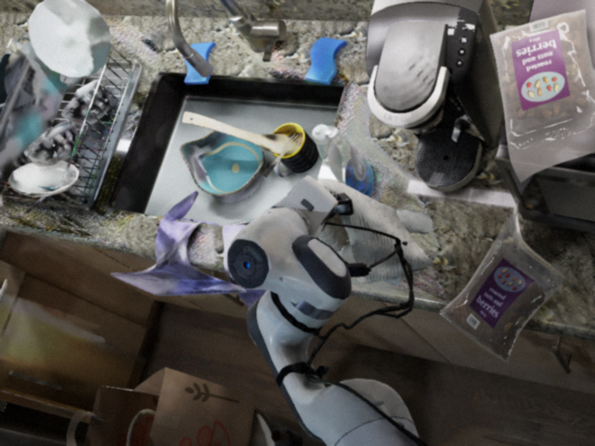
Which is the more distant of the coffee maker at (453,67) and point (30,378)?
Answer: point (30,378)
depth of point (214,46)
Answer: 202 centimeters
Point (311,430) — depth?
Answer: 112 centimeters
